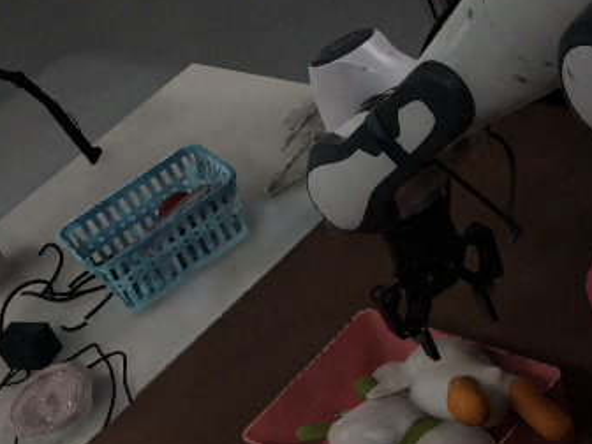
the round shallow tub at (53, 411) depth	203 centimeters
far object the blue basket at (140, 291) vs the white doll at (473, 390)	The blue basket
camera-nearest of the spot at (504, 430) and the spot at (159, 395)	The spot at (504, 430)
the black adapter at (20, 344) range from camera	217 centimeters
the spot at (32, 208) depth	262 centimeters
the spot at (344, 335) vs the spot at (199, 94) nearer	The spot at (344, 335)
the round shallow tub at (53, 411) / the black adapter at (20, 344) distance	18 centimeters
the spot at (60, 318) camera distance	229 centimeters
